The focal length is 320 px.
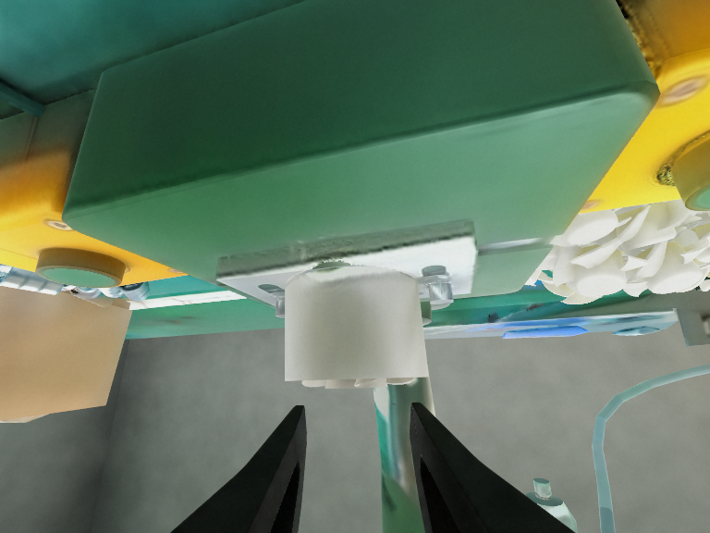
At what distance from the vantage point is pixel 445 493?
0.07 meters

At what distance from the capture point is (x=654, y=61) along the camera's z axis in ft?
0.21

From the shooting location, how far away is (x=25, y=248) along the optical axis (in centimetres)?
12.6

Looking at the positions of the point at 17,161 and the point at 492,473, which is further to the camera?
the point at 17,161

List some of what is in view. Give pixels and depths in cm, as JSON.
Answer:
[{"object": "heaped impeller", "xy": [594, 272], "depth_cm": 18.0}, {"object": "pneumatic press hose", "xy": [604, 491], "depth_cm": 24.3}]

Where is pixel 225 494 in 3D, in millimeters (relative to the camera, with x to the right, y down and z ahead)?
(-24, 41, 58)

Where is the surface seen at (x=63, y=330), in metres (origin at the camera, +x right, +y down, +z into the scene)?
(-0.314, 0.069, 0.343)

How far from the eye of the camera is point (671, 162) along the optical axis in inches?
3.65

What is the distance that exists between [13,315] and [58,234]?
0.929 ft

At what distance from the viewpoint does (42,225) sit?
0.11 m

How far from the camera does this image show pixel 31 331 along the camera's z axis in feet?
1.03

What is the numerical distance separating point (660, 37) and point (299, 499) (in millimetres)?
137

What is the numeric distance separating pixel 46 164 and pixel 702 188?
0.672ft

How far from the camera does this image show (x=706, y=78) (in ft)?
0.22

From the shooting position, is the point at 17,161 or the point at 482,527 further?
the point at 17,161

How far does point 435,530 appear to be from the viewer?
0.257 ft

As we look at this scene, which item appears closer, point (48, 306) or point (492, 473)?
point (492, 473)

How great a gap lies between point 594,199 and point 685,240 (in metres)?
0.16
